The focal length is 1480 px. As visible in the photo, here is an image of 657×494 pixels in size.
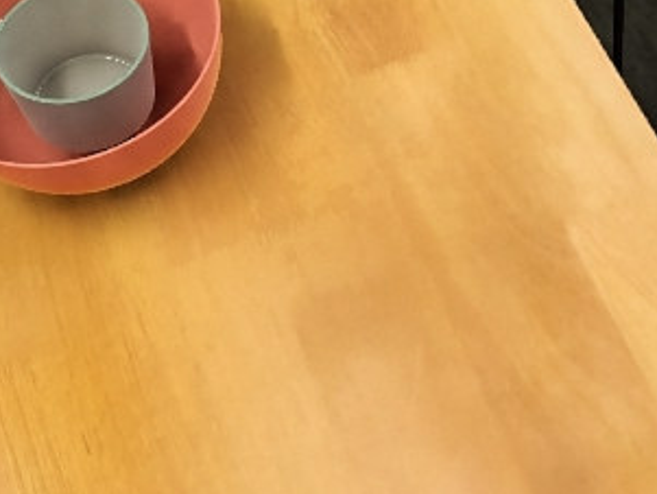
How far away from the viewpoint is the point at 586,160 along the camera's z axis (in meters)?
0.800

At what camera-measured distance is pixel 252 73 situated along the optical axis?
2.842ft

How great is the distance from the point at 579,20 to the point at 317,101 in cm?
15.9

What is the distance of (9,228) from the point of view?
83.3 cm

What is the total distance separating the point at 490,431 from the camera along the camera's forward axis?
72.5 cm

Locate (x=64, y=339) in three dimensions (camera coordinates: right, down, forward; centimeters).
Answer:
(-13.9, 4.9, 79.0)

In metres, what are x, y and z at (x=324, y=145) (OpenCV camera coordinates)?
(-0.002, -0.057, 0.831)

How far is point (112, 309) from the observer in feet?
2.609

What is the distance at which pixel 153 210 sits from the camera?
82.5cm

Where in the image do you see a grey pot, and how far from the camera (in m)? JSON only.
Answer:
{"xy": [68, 57], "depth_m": 0.876}

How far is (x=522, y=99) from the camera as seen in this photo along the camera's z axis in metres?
0.827

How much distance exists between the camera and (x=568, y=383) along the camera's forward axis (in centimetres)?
73.2
